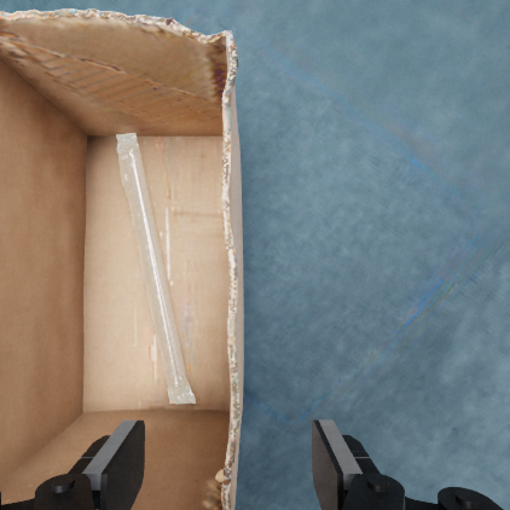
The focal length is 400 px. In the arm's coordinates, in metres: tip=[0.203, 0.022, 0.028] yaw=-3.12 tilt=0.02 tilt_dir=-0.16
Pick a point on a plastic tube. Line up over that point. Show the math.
Plastic tube: at (177, 392)
Spot straight below the gripper: (232, 419)
Offset right in the image: about -0.050 m
Offset up in the image: about -0.038 m, ignoring height (the point only appears above the landing spot because of the viewpoint)
Image right, in the arm's axes = (cos(yaw), sin(yaw)) = (cos(-3.12), sin(-3.12)) = (-1.000, -0.022)
Image up, in the arm's axes = (-sin(yaw), cos(yaw)) = (0.022, -1.000)
Move = offset right * image right + offset up * image up = -0.050 * (-1.000, -0.022) + (-0.038) * (0.022, -1.000) = (0.049, 0.039) m
Target = tip + move = (0.203, 0.022) + (0.049, 0.039) = (0.252, 0.061) m
Distance to move = sqrt(0.049^2 + 0.039^2) = 0.063 m
Lined up to begin with (within 0.02 m)? 0.063 >= 0.02, so no
